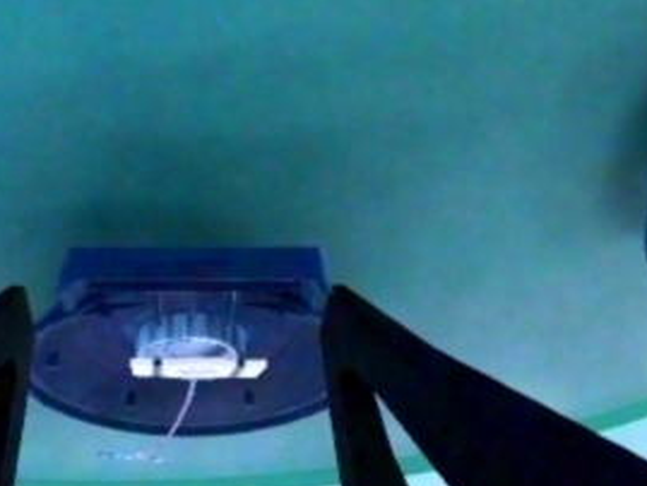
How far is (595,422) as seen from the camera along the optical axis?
0.402 meters

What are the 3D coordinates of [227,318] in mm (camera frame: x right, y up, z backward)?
(-21, -17, -121)

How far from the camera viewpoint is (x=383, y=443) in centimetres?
9.7

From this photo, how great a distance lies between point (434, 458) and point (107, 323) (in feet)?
0.377

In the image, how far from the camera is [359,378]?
0.104 meters

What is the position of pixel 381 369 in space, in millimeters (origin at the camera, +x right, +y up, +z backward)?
(9, -19, -84)

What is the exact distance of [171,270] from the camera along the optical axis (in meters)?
0.092

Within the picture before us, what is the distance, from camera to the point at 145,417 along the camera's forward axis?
18.9 centimetres

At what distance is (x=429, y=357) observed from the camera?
0.256ft

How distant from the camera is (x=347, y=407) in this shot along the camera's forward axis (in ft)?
0.328

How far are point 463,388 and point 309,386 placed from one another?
0.403ft

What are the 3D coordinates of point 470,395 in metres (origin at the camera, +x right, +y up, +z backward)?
(0.019, -0.019, -0.067)

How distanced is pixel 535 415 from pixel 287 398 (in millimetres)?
139

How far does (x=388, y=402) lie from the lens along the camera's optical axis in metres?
0.081

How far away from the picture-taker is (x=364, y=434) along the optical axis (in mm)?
98
